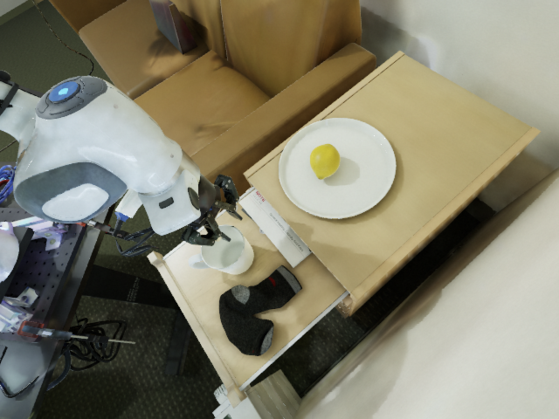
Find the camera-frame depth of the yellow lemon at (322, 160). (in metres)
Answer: 0.600 m
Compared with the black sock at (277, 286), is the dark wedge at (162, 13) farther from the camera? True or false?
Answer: true
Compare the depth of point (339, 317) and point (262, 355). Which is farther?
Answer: point (339, 317)
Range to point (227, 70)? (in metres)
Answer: 1.295 m
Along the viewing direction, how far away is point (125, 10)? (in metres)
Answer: 1.629 m
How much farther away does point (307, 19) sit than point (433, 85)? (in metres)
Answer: 0.112 m
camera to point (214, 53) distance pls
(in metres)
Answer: 1.374 m
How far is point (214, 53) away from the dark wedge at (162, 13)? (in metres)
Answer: 0.273 m
